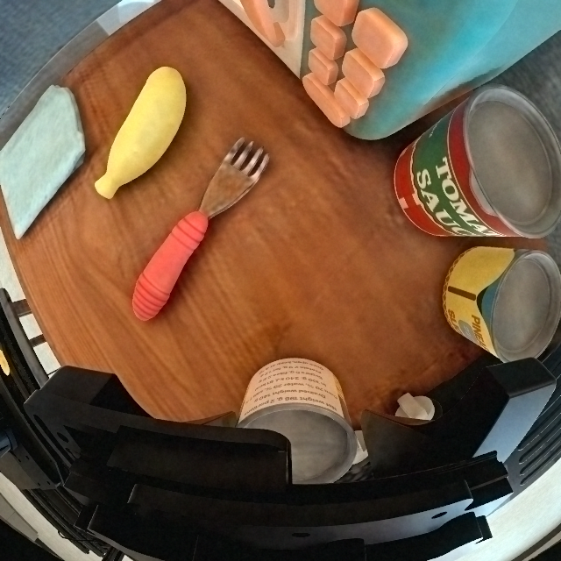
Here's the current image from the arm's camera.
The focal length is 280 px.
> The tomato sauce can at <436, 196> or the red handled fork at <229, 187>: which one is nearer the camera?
the tomato sauce can
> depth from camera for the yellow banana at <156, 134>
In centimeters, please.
13.5 cm
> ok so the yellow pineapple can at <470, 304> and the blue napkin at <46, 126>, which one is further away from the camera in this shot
the blue napkin
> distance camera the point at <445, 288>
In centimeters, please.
15.8 cm
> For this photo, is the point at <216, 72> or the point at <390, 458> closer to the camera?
the point at <390, 458>
